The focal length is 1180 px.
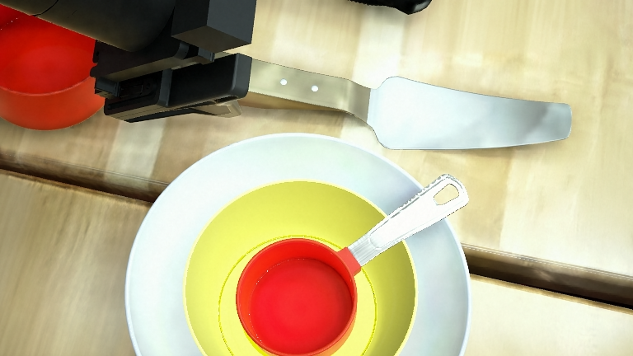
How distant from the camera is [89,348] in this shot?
25.49 inches

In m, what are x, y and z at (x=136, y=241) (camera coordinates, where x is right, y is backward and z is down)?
(-0.091, -0.595, 0.032)

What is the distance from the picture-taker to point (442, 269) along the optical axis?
0.621m

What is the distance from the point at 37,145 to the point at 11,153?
0.015 metres

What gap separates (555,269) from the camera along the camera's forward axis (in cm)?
69.6

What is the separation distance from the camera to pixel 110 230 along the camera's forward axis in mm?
677

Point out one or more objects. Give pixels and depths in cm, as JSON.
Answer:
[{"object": "utensil", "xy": [425, 114], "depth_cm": 72.6}, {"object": "red measuring cup", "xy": [311, 301], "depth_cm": 63.0}]

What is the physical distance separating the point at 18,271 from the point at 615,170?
14.21 inches

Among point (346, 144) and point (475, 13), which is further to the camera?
point (475, 13)

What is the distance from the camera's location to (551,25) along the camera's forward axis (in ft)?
2.508

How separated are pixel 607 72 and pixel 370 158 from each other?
207mm

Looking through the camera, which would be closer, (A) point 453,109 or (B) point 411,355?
(B) point 411,355

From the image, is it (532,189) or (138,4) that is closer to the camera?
(138,4)

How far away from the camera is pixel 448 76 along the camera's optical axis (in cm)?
74.2

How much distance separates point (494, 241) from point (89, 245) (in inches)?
9.28

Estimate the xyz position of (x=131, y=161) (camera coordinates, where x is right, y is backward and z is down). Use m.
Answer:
(-0.109, -0.697, -0.010)

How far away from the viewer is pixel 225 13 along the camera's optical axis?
50.2cm

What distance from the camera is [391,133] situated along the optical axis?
0.719 metres
